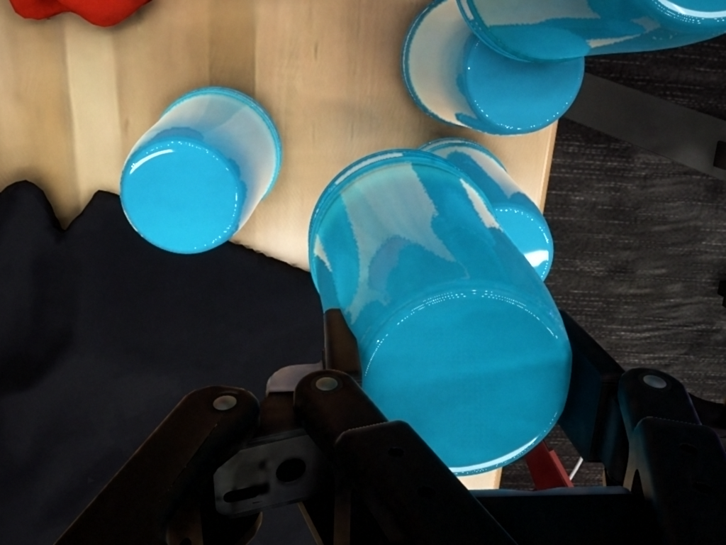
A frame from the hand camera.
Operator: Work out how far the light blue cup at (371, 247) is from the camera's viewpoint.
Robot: ~0.166 m
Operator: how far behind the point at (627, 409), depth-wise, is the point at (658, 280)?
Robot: ~1.420 m
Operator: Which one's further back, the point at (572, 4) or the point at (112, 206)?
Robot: the point at (112, 206)
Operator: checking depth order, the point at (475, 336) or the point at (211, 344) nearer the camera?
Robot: the point at (475, 336)
